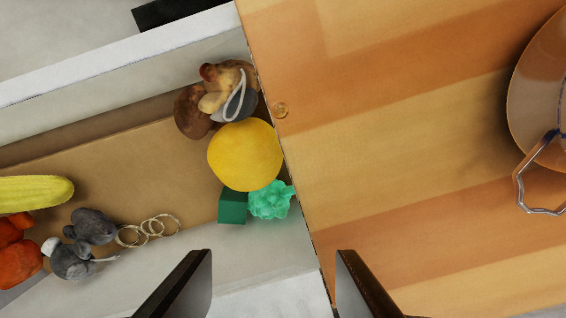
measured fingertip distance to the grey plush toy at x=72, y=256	239 mm
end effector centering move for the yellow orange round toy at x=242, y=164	left: 26 mm and up: 34 mm
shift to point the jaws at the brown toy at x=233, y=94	left: 31 mm and up: 84 mm
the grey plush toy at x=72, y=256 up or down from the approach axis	down
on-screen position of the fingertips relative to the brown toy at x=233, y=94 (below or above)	below
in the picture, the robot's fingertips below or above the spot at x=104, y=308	above
